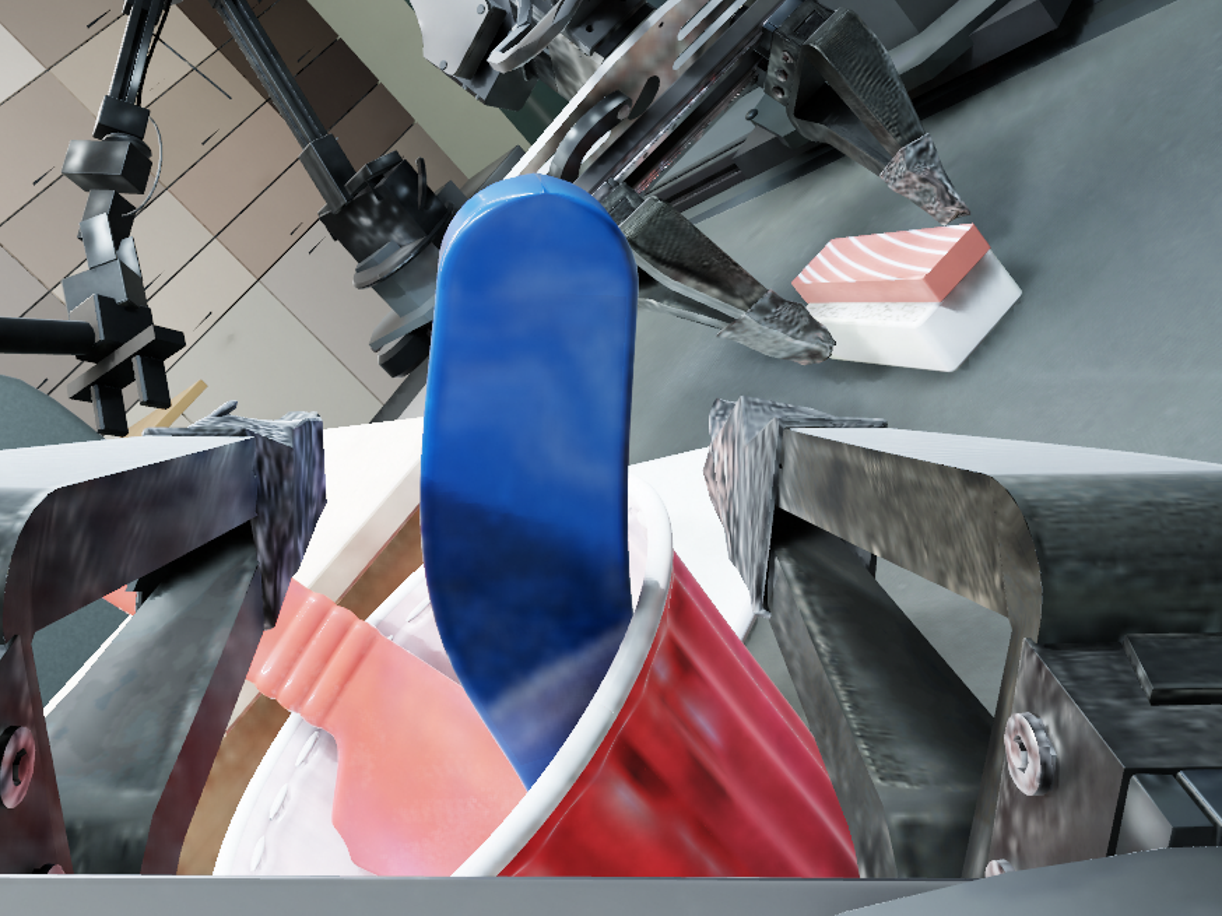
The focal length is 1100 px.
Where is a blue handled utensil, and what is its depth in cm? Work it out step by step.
Pixel: (562, 382)
Endpoints: (419, 481), (629, 484)
Size in pixels = √((629 - 419)² + (484 - 481)²) = 210 px
Real size ≈ 2.7 cm
Depth = focal length × real size / size in pixels = 1100 × 2.7 / 210 = 14.1 cm
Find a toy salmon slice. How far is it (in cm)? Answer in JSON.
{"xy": [845, 273], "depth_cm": 37.9}
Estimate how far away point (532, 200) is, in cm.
12.6
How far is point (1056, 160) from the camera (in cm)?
40.5
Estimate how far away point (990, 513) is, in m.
0.08
